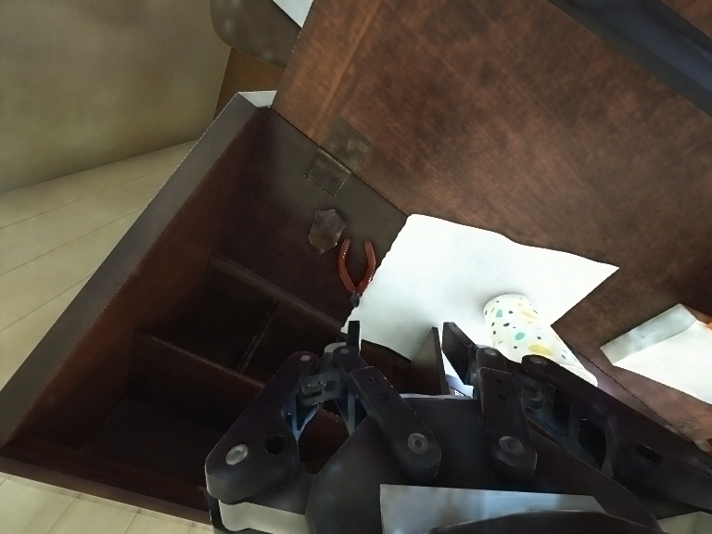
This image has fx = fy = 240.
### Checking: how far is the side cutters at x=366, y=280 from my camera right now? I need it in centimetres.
33.2 centimetres

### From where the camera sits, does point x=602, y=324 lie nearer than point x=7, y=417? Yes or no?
no

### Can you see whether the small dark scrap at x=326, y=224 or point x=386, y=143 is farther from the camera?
the small dark scrap at x=326, y=224

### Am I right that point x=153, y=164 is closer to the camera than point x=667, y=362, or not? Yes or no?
no

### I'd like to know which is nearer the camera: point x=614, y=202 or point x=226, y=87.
point x=614, y=202

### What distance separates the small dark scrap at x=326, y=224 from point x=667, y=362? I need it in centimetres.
50.0 centimetres

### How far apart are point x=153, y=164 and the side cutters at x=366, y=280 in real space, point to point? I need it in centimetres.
87.2 centimetres

